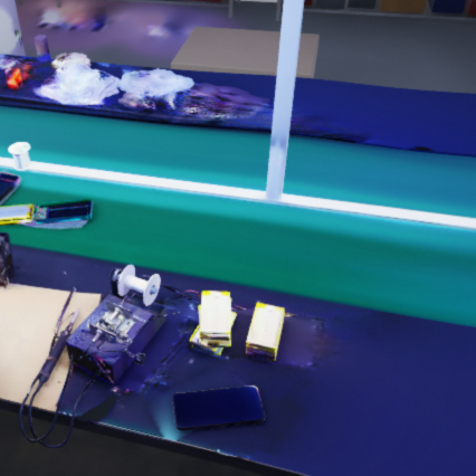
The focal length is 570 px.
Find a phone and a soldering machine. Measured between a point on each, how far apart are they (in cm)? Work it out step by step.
Phone: at (250, 406), depth ≈ 106.7 cm
Soldering machine: at (127, 314), depth ≈ 116.1 cm
Difference across the image ≈ 28.1 cm
Depth difference = 116.1 - 106.7 = 9.4 cm
Distance = sqrt(difference across the image^2 + depth difference^2) = sqrt(28.1^2 + 9.4^2) = 29.6 cm
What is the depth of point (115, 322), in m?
1.17
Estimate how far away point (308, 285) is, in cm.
132.2
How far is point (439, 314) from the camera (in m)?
1.24
